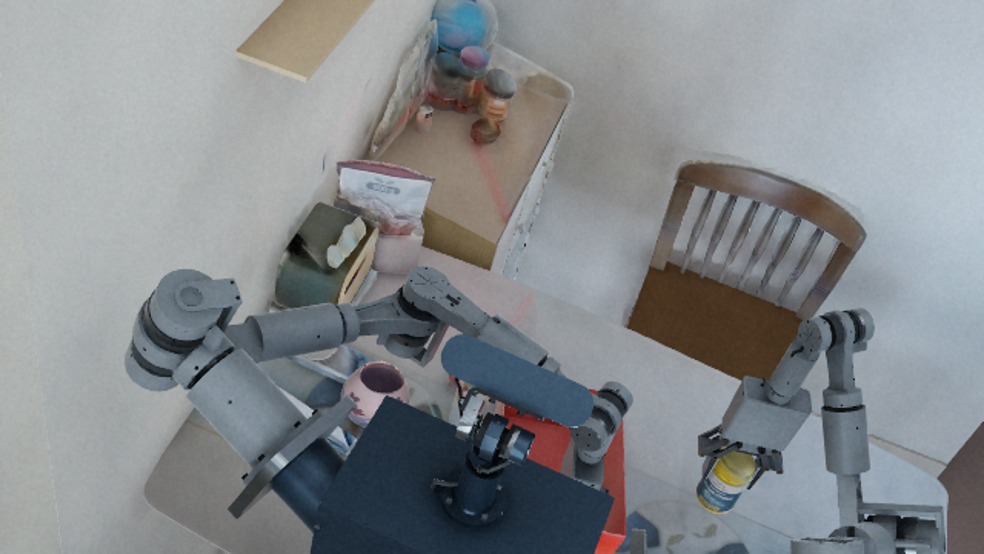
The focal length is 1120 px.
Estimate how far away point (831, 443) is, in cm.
148.9
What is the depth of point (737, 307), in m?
2.709
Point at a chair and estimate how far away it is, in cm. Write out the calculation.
Pixel: (746, 337)
Edge pixels: (659, 230), (820, 304)
Size in pixels = sqrt((820 - 659)^2 + (304 - 230)^2) = 177 px
True size ≈ 42.3 cm
Distance from the camera = focal length * true size / size in pixels = 1120 * 42.3 / 177 = 267.7 cm
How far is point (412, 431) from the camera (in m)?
1.207
